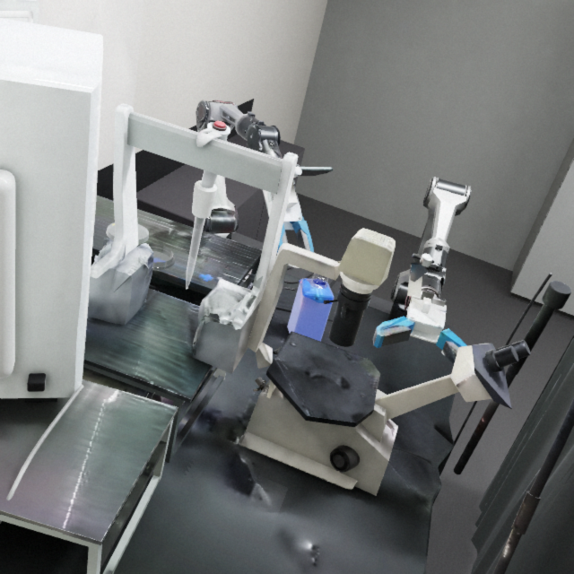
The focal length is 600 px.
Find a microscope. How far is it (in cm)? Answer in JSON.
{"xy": [315, 434], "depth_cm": 107.5}
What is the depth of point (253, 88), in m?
2.979
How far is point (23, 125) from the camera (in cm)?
65.2
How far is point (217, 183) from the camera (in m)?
1.624
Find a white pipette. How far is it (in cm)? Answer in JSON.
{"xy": [206, 190], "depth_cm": 98.8}
